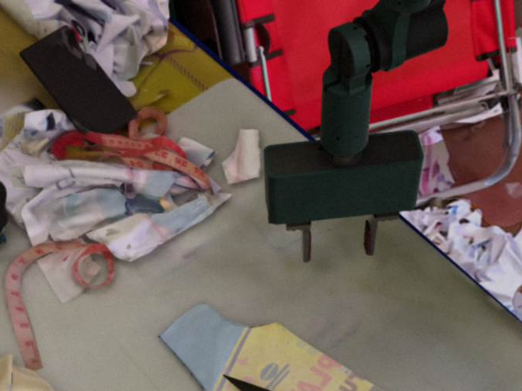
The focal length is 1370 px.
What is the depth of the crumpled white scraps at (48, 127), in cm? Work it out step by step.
True size ≈ 5.1 cm
Opposite edges: (45, 151), (51, 109)
Size in the image = √((51 - 45)² + (151 - 109)²) = 42 px
Depth = focal length × true size / size in the image = 1370 × 5.1 / 42 = 166.4 cm
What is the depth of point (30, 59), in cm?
171.1
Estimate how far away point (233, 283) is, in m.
1.54
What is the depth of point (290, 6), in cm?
238.4
